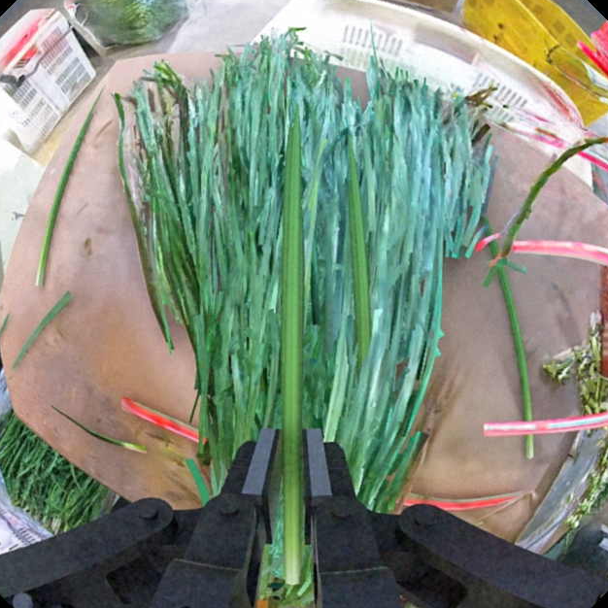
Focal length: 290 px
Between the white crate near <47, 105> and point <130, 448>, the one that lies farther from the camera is the white crate near <47, 105>.
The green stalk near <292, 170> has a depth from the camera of 121 millimeters.
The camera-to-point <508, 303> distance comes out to 185 millimeters.
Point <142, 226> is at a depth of 179 millimeters.
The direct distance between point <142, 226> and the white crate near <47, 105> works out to 1027 millimeters.
